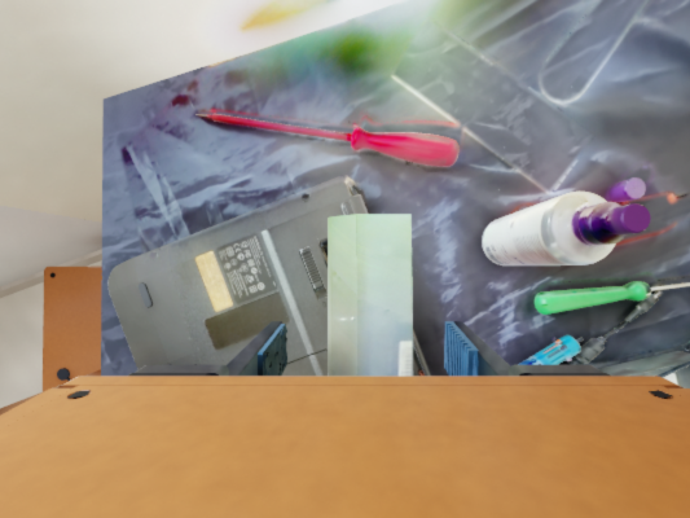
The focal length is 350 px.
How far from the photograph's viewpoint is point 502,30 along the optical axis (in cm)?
34.8

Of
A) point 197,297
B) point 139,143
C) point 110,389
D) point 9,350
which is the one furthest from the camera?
point 9,350

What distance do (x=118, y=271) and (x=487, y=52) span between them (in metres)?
0.41

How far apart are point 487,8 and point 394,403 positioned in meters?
0.42

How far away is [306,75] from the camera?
359 millimetres

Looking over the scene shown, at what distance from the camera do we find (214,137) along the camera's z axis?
0.36 metres

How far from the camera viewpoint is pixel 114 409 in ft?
0.26

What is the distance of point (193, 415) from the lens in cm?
7.6

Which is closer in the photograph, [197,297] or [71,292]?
[197,297]

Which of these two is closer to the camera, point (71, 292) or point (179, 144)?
point (179, 144)

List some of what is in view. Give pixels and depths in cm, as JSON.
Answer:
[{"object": "green handled screwdriver", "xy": [642, 292], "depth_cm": 31.6}, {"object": "purple cap", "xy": [631, 191], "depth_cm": 31.8}, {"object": "bottle", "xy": [548, 233], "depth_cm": 21.5}, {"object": "red handled long screwdriver", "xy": [427, 153], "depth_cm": 32.3}]

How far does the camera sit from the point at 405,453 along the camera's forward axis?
2.42 inches

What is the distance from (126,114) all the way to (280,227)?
0.688 feet

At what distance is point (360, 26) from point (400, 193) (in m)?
0.17

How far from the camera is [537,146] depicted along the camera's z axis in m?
0.34

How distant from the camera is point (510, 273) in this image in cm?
34.2

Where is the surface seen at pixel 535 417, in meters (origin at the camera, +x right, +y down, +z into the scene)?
(0.040, 0.033, 0.071)

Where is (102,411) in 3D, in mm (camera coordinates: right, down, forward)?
(-52, 33, 79)
